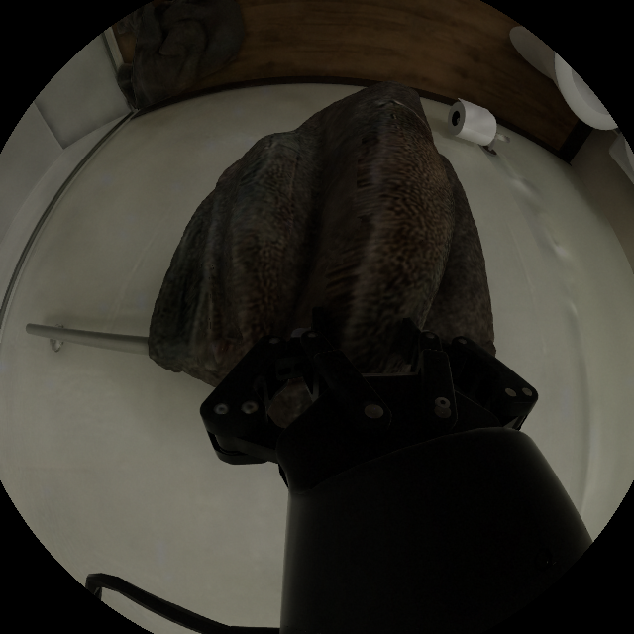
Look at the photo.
Q: Please determine how far apart point 499,192 and point 133,445 are. (in cm)
A: 82.7
Q: the toilet roll near 476,121 vs the crumpled bath mat near 162,85, which is further away
A: crumpled bath mat
Q: How far is it from the crumpled bath mat near 162,85 over to the toilet roll near 476,121? (in cm)
A: 117.1
